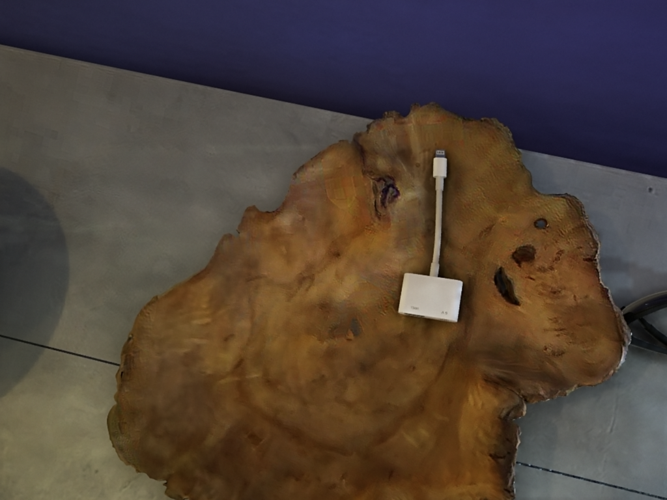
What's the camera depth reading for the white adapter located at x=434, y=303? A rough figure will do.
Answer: 43 cm, roughly.
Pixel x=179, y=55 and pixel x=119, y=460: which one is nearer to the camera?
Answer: Pixel x=119, y=460 is in front.
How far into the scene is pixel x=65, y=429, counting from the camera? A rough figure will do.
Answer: It's roughly 43 cm from the lens.
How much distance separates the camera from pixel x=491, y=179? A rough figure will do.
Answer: 45 cm or so.
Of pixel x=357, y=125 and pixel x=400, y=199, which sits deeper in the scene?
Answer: Probably pixel x=357, y=125.
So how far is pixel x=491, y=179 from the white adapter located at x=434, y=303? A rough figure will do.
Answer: I get 9 cm.
